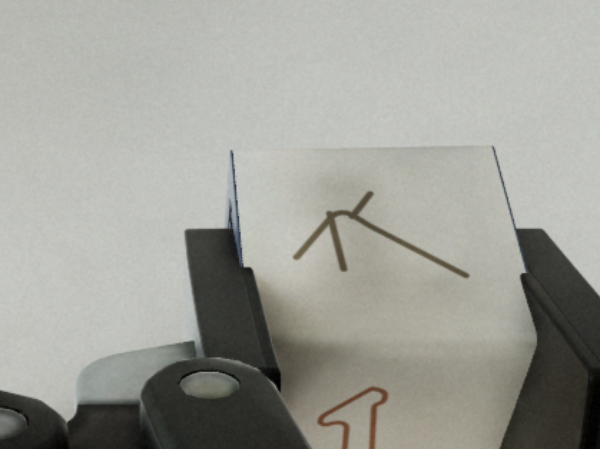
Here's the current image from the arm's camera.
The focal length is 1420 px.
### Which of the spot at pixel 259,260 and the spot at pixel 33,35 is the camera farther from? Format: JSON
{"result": "spot at pixel 33,35"}

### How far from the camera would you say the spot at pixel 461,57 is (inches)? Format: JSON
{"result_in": 13.2}

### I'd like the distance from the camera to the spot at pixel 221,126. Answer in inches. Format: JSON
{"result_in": 13.3}

